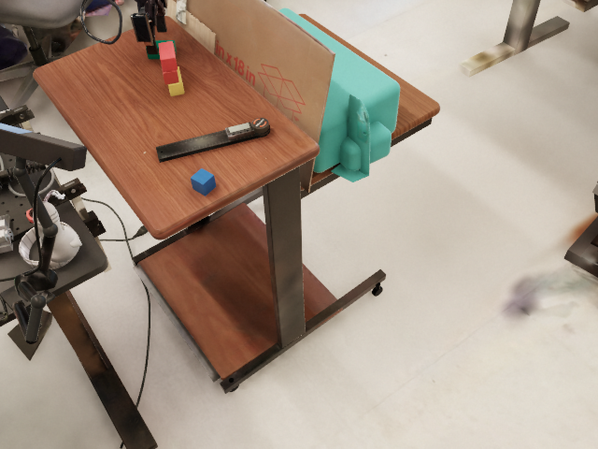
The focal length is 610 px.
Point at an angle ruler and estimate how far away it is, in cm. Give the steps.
Location: (262, 127)
Opposite edges: (157, 153), (269, 125)
Apparent size = sqrt((269 - 157)^2 + (153 - 125)^2) = 115 px
Actual size ≈ 21.4 cm
Distance from the camera = focal length * actual size / apparent size = 610 * 21.4 / 115 = 113.5 cm
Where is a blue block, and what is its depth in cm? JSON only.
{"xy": [203, 177], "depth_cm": 105.0}
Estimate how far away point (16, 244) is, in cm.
104.3
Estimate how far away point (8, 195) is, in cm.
110.5
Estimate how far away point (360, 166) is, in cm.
124.7
